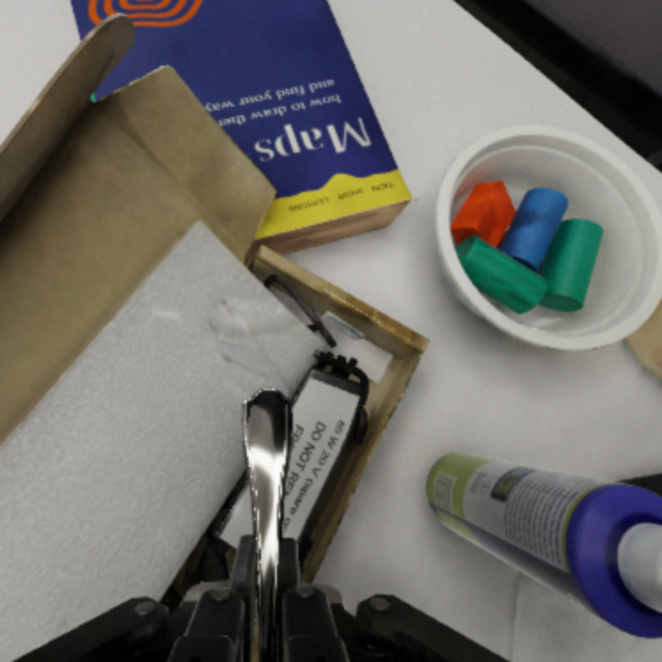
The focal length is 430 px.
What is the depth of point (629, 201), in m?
0.29
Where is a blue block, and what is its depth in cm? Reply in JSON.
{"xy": [536, 233], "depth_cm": 29.8}
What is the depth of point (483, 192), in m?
0.31
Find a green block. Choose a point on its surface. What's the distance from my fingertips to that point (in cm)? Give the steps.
Where the fingertips would meet: at (267, 567), depth ≈ 15.2 cm
Green block: at (577, 240), depth ≈ 29.3 cm
Ahead = object depth − fingertip depth = 29.3 − 15.2 = 14.1 cm
Right of the fingertips ≈ 21.0 cm
Down from the fingertips ≈ -13.9 cm
Total distance = √(ahead² + right² + down²) = √(14.1² + 21.0² + (-13.9)²) = 28.9 cm
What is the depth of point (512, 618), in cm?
27.4
